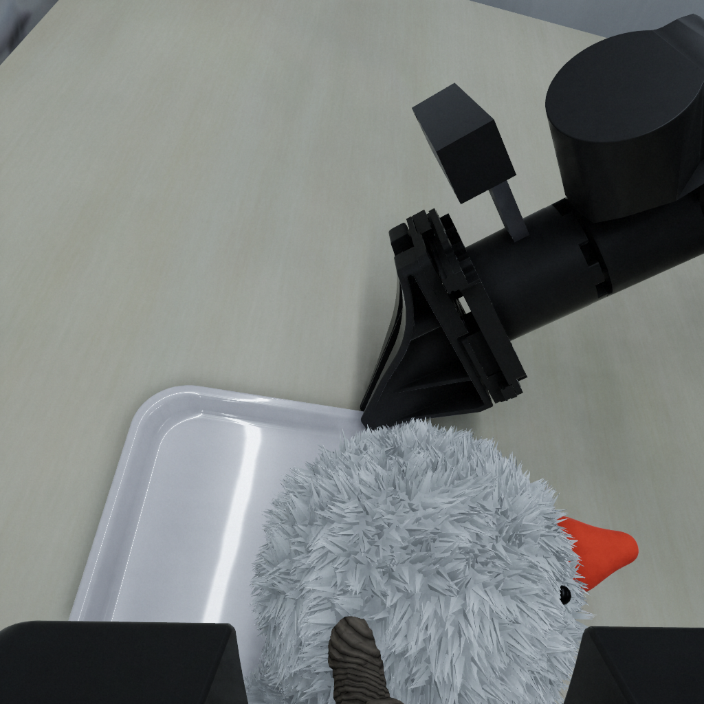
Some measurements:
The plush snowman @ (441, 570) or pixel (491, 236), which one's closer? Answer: plush snowman @ (441, 570)
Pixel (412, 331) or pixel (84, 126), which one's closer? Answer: pixel (412, 331)
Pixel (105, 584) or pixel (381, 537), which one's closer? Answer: pixel (381, 537)
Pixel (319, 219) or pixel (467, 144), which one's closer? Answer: pixel (467, 144)
